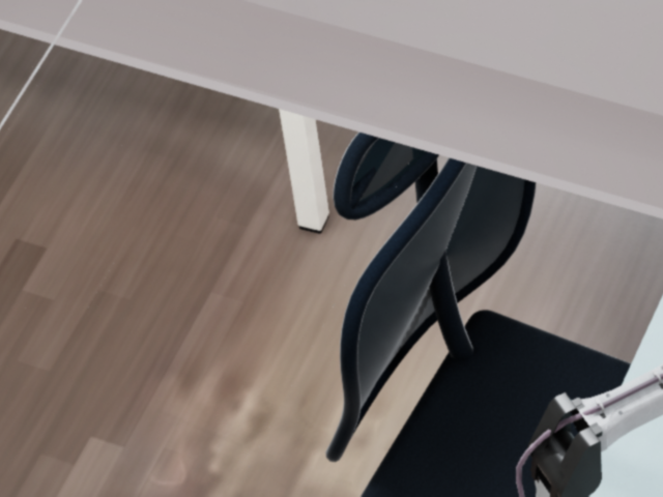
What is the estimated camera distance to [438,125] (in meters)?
2.070

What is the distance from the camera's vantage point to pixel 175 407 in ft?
16.972

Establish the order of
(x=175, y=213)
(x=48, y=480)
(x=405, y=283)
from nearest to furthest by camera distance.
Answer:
(x=405, y=283) < (x=48, y=480) < (x=175, y=213)

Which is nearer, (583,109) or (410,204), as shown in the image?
(583,109)

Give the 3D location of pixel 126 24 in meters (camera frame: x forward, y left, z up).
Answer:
(2.159, 0.160, 0.176)

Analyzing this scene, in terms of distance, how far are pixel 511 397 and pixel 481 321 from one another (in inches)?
6.44

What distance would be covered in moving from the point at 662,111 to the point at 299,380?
316.5cm

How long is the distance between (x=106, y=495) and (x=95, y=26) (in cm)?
298.3

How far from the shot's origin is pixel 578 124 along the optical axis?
2059 mm

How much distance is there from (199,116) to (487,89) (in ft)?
11.613

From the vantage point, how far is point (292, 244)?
5.382m

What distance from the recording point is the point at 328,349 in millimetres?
5223

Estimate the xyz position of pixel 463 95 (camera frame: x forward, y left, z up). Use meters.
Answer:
(2.086, -0.100, 0.116)

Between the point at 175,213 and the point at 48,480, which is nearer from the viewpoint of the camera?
the point at 48,480

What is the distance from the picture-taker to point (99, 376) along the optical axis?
5.232 m

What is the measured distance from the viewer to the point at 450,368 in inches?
181.19

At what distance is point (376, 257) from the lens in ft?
13.574
